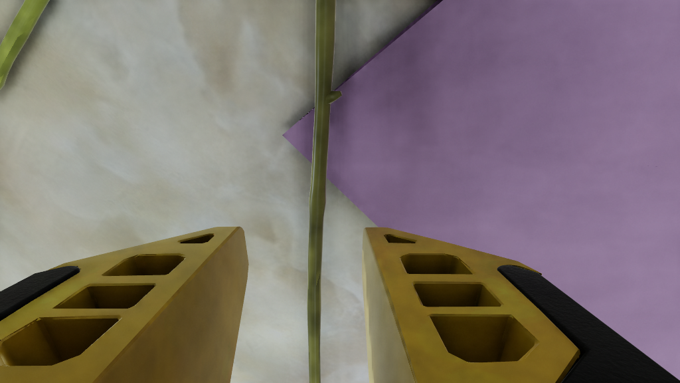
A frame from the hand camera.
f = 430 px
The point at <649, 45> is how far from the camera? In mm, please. 99 millimetres
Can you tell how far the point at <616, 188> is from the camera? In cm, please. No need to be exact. 12 centimetres
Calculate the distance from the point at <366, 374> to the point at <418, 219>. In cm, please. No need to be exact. 9 centimetres
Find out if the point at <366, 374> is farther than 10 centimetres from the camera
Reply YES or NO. YES
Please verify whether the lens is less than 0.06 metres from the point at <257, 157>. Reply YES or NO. NO
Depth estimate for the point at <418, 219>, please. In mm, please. 137 millimetres
